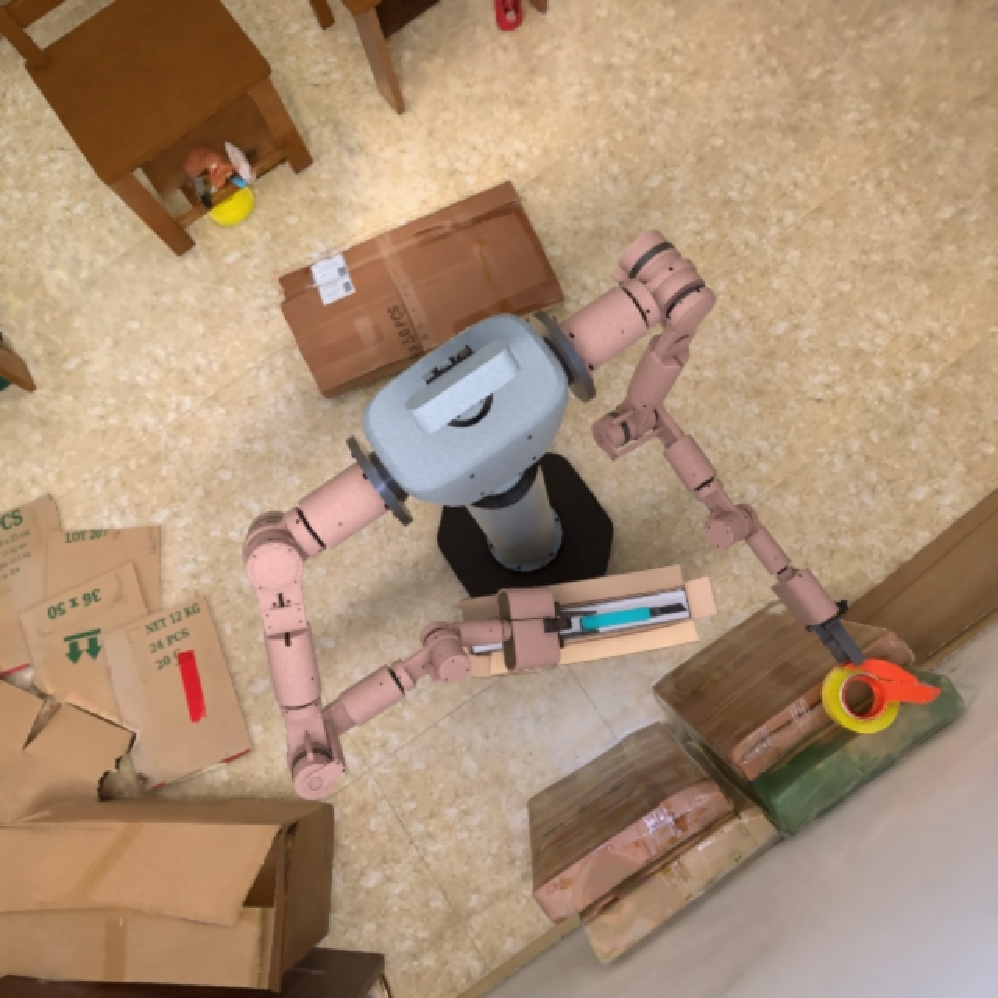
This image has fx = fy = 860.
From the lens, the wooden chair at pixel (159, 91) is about 2.34 metres away.
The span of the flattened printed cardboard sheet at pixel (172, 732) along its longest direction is 0.47 metres.
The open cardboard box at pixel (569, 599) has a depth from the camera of 1.74 metres.
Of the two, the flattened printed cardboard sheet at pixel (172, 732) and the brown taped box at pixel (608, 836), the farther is the flattened printed cardboard sheet.
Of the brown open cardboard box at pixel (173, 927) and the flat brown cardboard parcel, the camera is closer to the brown open cardboard box.
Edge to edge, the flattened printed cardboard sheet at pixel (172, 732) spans 0.33 metres.
